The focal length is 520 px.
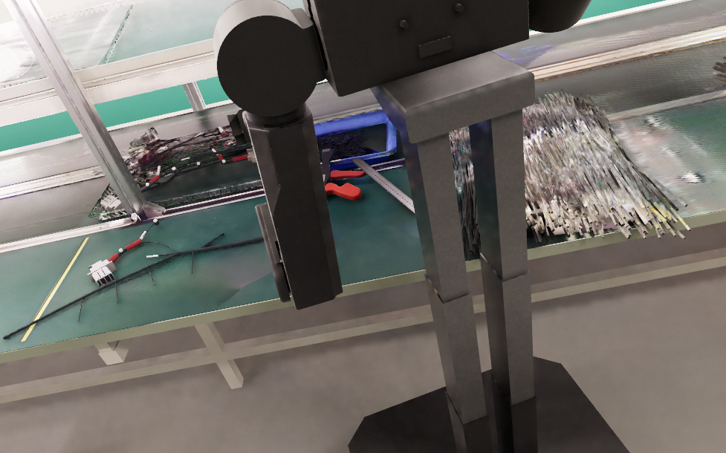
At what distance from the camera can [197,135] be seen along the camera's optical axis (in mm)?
1639

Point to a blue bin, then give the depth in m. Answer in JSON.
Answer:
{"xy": [353, 119], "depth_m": 1.631}

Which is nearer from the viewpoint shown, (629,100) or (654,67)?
(629,100)

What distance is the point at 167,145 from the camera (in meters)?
1.631

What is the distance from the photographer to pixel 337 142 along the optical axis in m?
1.556

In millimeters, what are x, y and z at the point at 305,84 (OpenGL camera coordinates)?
(-70, 175, -636)

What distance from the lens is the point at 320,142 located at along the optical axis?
62.10 inches

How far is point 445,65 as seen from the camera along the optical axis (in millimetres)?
649

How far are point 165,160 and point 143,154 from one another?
0.077 m

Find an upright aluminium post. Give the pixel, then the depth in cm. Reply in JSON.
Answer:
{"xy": [30, 24], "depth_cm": 113.0}

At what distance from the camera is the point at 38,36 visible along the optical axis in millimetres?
1144

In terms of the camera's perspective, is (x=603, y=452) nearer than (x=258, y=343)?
Yes

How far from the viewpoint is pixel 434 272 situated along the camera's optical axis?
2.441 ft

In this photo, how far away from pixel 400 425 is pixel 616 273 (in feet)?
2.856

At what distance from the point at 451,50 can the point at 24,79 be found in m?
1.128

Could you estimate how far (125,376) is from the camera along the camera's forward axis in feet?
5.900

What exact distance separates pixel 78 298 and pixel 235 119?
559mm

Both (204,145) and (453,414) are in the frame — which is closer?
(453,414)

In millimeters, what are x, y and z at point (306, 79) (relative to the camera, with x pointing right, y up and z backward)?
(-69, 180, -633)
